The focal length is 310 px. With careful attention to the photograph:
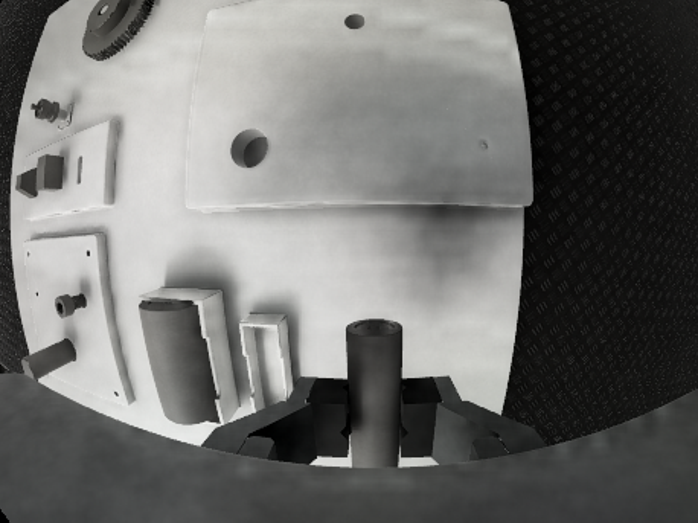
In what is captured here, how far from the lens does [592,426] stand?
14.3 cm

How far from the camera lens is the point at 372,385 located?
0.074 meters

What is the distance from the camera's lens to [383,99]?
109 millimetres

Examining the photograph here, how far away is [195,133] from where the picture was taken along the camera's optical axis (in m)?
0.116

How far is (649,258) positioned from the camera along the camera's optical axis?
0.126m

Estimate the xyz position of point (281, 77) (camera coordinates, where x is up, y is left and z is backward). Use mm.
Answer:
(77, 29, -111)

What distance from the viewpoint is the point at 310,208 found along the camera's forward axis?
131 mm

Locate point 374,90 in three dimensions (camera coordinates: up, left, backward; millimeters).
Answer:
(68, -9, -109)

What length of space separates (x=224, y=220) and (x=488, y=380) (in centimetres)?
15.1

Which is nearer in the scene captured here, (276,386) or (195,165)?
(195,165)

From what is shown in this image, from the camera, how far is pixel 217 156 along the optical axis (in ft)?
0.384

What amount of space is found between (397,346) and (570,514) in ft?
0.190

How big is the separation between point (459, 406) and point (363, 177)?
8.6 cm

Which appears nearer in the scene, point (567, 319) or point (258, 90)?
point (258, 90)

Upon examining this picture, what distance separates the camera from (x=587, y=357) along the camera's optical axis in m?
0.138

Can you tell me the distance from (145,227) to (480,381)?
0.191 metres
